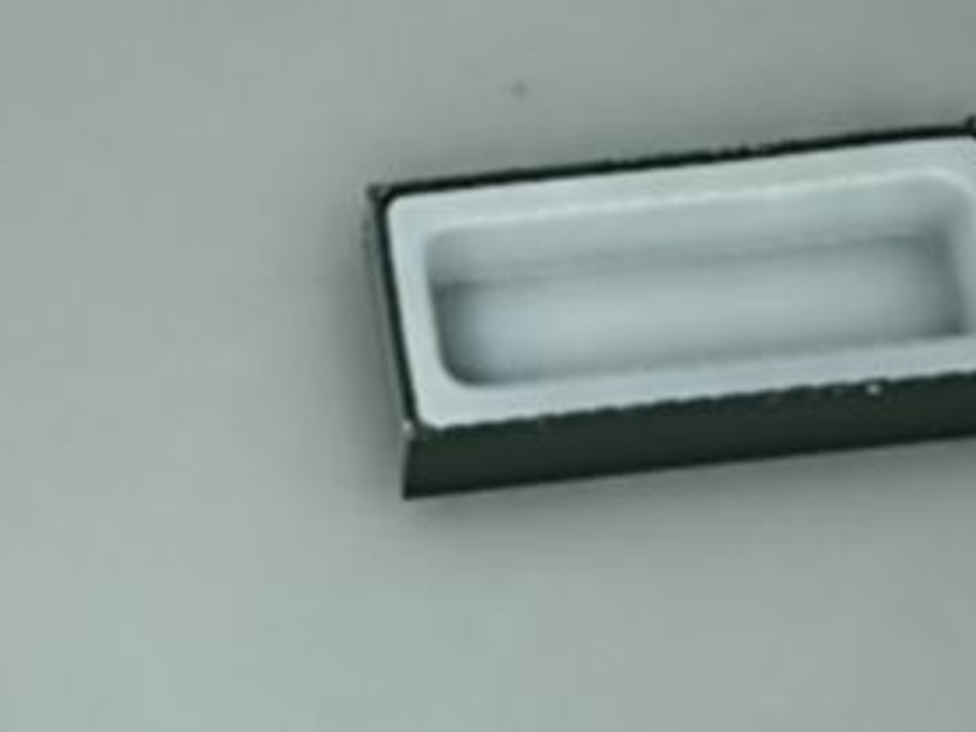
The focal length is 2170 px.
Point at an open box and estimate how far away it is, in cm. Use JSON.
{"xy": [610, 257], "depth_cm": 36.7}
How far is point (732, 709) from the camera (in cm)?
34.2
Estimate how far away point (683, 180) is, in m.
0.355
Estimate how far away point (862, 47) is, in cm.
39.4
